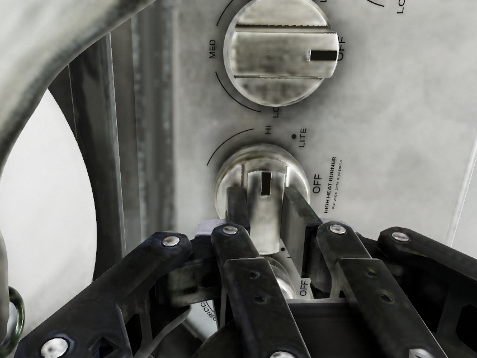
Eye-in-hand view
Q: Tell me whether the point at (106, 69) is left or right of the end effector.
A: left
Q: Tell me how to nudge the arm so it's aiming right at the point at (337, 149). Report lengths in inches.
A: 1.6 right, 0.7 up
Q: The point at (473, 250) — how much sideways and how much up or down to line up? Report lengths in inches.
A: 4.7 right, 1.5 down
Q: Still short of the point at (337, 149) after the jaws advance 0.4 in straight ahead?
A: yes
Q: Find the gripper-frame vertical offset from the pointing axis to the point at (106, 69). Report lengths in inches.
A: 2.3 up
